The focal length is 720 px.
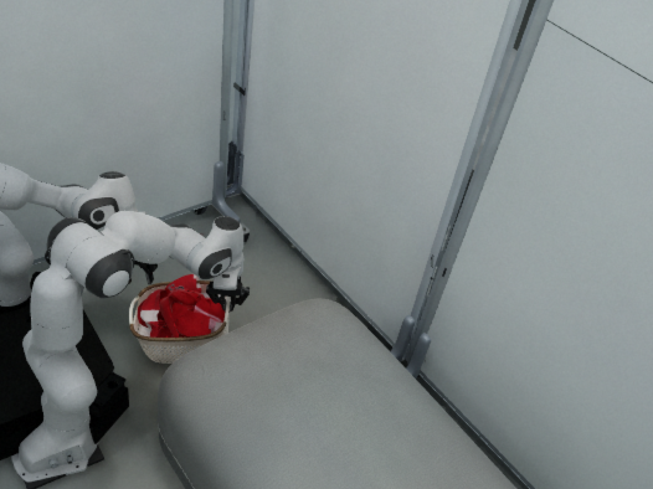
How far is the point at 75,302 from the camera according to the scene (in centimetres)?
155.3

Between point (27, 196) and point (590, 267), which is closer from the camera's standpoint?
point (590, 267)

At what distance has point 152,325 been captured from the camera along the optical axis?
2.138 metres

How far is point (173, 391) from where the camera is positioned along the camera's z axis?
5.807 feet

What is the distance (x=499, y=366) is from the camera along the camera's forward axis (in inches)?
75.71

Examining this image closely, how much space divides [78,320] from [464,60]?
1053mm

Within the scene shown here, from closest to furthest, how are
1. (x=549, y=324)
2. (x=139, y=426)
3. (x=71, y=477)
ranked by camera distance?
1. (x=549, y=324)
2. (x=71, y=477)
3. (x=139, y=426)

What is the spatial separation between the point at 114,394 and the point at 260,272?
0.784 m

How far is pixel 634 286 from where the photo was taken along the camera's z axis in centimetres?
149.9

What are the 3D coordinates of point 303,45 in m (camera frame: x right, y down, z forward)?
(-0.069, -0.589, 2.158)

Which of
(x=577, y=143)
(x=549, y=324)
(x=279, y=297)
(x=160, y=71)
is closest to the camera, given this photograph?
(x=577, y=143)

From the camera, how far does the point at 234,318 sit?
237.5 centimetres

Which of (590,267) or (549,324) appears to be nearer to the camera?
(590,267)

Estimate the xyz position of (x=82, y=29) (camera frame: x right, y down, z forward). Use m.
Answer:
(-0.662, -0.584, 1.961)

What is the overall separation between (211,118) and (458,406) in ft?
4.026

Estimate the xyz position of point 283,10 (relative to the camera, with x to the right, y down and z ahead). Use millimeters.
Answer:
(-129, -700, 2182)

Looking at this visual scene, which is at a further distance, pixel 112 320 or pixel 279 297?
pixel 279 297

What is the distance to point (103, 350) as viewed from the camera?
6.682 ft

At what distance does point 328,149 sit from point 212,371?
809 mm

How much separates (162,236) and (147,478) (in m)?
0.700

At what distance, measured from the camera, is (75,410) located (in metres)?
1.649

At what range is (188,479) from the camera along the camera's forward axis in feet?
5.913

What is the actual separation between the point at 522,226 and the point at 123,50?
1.219 meters
